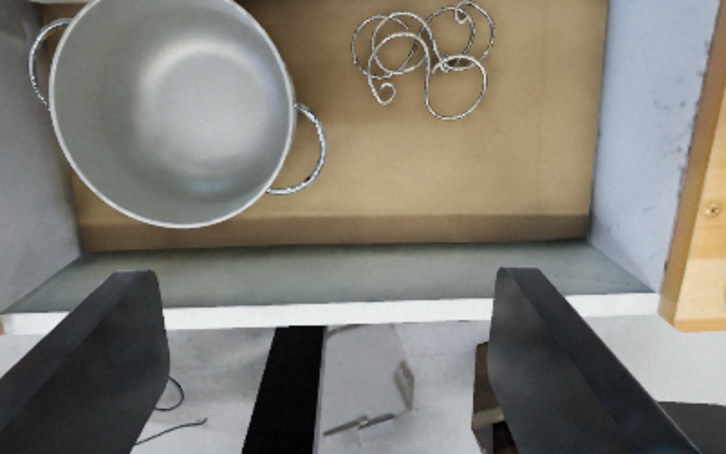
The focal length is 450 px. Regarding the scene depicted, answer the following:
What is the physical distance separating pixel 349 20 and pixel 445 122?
8.2 centimetres

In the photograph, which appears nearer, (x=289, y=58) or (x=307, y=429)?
(x=289, y=58)

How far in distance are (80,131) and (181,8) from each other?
0.084m

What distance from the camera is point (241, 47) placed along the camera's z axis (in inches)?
10.20

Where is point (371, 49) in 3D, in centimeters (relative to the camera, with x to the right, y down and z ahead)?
(0.5, -10.3, 25.9)

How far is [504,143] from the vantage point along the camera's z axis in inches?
10.81

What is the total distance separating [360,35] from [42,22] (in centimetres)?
18.8

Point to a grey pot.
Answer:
[201, 138]

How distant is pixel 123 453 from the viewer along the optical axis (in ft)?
0.205

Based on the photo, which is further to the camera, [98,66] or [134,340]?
[98,66]

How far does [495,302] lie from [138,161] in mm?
251

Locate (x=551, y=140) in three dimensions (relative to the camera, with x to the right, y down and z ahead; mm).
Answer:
(114, -53, 273)

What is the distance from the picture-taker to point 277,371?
0.614 m

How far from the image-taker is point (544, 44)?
259mm

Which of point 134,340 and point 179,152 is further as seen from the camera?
point 179,152

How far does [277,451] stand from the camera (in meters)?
0.489

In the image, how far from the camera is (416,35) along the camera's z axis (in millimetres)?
253

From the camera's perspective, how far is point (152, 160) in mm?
271
